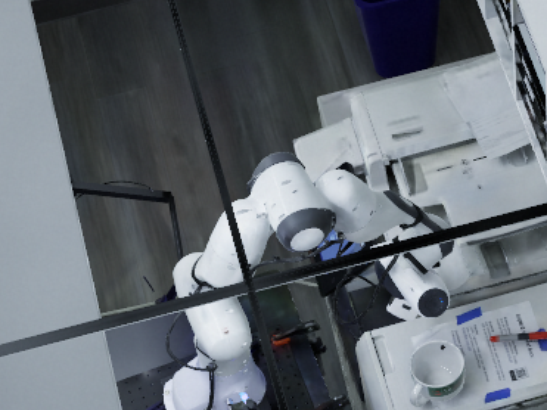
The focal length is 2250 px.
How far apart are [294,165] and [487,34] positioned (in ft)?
8.172

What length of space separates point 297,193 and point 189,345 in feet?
2.508

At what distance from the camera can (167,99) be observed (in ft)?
22.434

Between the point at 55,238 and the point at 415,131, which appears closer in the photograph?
the point at 55,238

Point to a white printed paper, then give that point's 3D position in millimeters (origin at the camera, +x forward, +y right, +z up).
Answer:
(482,365), at (4994, 465, -355)

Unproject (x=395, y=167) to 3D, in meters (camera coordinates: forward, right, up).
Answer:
(5.206, 0.283, 0.087)

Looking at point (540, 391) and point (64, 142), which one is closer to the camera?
point (540, 391)

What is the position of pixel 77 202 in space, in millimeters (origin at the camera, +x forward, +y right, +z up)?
(6648, -576, 6)

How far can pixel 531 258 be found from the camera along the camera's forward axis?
5058mm

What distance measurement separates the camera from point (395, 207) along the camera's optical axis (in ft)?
15.029

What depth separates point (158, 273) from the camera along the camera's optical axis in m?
6.465

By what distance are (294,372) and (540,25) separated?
0.996 m

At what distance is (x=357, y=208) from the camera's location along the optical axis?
448.0cm

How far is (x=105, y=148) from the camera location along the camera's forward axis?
6.755m

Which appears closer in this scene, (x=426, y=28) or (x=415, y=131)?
(x=415, y=131)

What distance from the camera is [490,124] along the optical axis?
518.8cm

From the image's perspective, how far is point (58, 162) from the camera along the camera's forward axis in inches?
147.42

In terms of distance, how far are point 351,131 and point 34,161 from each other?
1.753m
